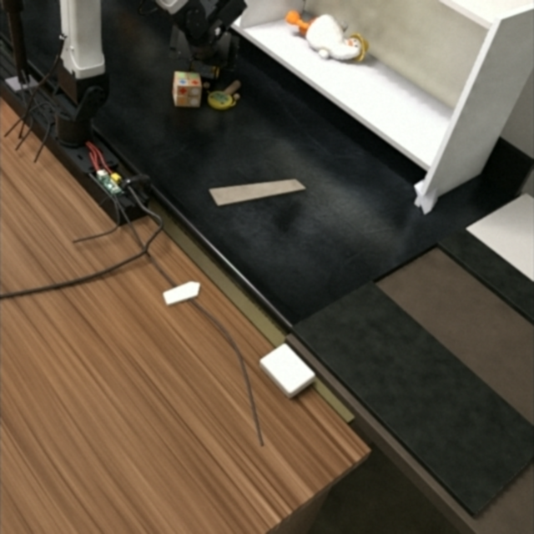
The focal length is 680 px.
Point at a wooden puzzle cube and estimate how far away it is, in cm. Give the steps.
Position in the image: (182, 89)
Opposite edges: (185, 106), (188, 72)
Size in pixels = √((188 − 185)² + (106 − 72)²) = 34 px
Real size ≈ 6.9 cm
Distance = focal length × real size / size in pixels = 680 × 6.9 / 34 = 138.0 cm
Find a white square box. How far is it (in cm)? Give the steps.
Position in the image: (284, 373)
Opposite edges: (270, 352), (303, 388)
Size in pixels = √((303 − 270)² + (388 − 352)²) = 49 px
Real size ≈ 7.1 cm
Distance = focal length × real size / size in pixels = 680 × 7.1 / 49 = 98.5 cm
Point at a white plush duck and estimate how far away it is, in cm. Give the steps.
Position in the image: (325, 32)
Opposite edges: (314, 48), (337, 21)
Size in pixels = √((337 − 314)² + (48 − 21)²) = 35 px
Real size ≈ 7.2 cm
Distance = focal length × real size / size in pixels = 680 × 7.2 / 35 = 139.9 cm
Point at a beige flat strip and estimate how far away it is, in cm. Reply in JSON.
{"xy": [234, 198], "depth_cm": 121.5}
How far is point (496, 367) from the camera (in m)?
1.07
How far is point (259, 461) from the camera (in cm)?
91.0
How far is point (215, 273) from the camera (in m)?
1.13
